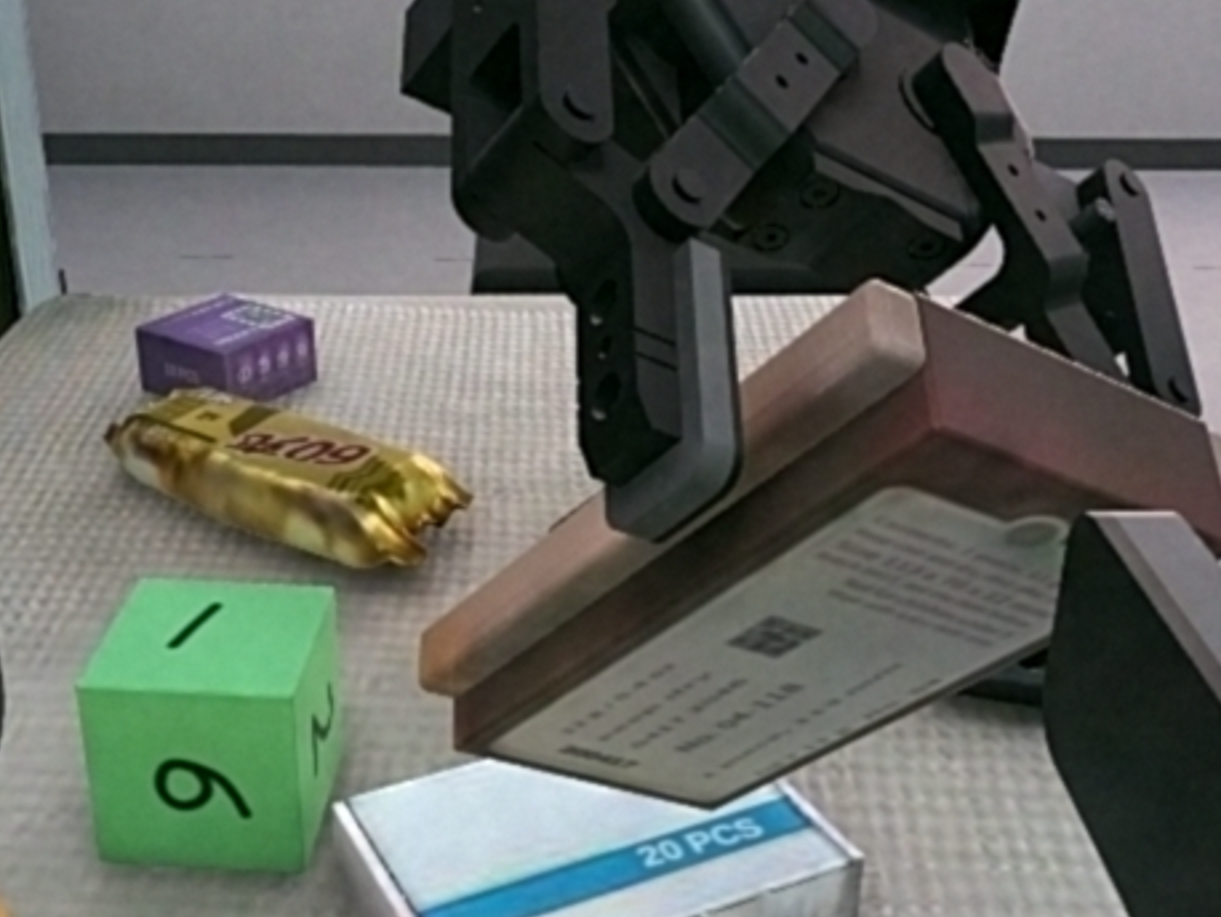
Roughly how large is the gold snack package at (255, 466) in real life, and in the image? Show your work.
Real size ≈ 15.6 cm
Opposite edges: (123, 422), (438, 527)
Size in pixels = sqrt((438 - 123)^2 + (527 - 422)^2) = 332 px
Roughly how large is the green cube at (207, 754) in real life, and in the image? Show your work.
Real size ≈ 9.1 cm
Opposite edges: (202, 866), (215, 581)
Size in pixels = sqrt((215 - 202)^2 + (866 - 581)^2) = 285 px
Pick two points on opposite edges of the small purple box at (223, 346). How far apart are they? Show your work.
Real size ≈ 9.4 cm
Opposite edges: (136, 340), (316, 354)
Size in pixels = sqrt((316 - 136)^2 + (354 - 340)^2) = 181 px
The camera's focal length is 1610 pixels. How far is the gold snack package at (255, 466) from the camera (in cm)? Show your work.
Distance = focal length * real size / size in pixels = 1610 * 15.6 / 332 = 75.7 cm
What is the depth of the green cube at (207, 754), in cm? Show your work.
Distance = focal length * real size / size in pixels = 1610 * 9.1 / 285 = 51.4 cm
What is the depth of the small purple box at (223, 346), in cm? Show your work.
Distance = focal length * real size / size in pixels = 1610 * 9.4 / 181 = 83.6 cm
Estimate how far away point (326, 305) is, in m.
0.978
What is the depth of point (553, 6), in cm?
22.6
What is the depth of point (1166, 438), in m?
0.214
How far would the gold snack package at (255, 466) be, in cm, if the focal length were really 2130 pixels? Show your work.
Distance = focal length * real size / size in pixels = 2130 * 15.6 / 332 = 100.1 cm
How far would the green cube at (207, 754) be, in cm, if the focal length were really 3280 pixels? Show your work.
Distance = focal length * real size / size in pixels = 3280 * 9.1 / 285 = 104.7 cm
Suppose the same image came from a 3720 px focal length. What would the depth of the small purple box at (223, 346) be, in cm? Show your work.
Distance = focal length * real size / size in pixels = 3720 * 9.4 / 181 = 193.2 cm
